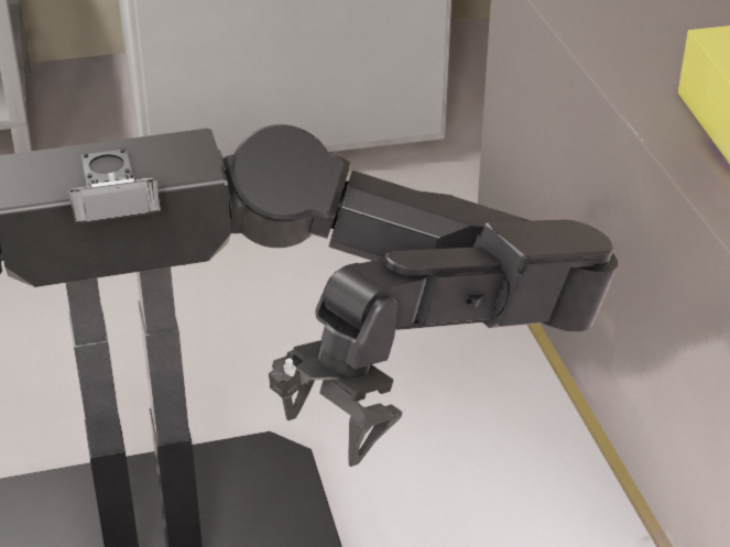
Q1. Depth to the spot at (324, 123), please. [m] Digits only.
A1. 3.50

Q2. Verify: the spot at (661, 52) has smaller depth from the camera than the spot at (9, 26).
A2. yes

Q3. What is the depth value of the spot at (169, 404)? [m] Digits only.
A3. 2.01

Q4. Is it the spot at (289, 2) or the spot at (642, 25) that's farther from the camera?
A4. spot at (289, 2)

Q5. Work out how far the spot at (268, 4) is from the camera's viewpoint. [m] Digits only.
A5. 3.27

